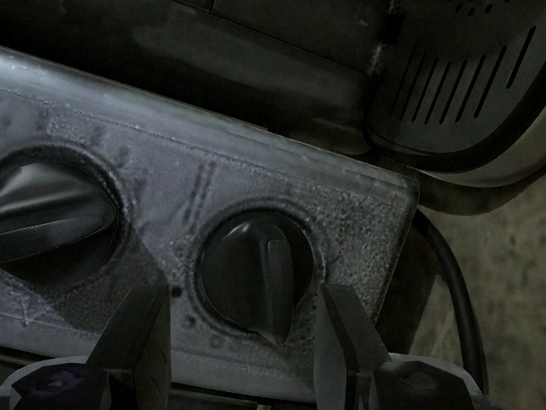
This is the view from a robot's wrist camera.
the coffee maker drip plate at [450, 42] L/R of the gripper	right
the surface at [182, 144] L/R of the gripper	left
the surface at [389, 134] L/R of the gripper	right
the surface at [32, 125] L/R of the gripper	left
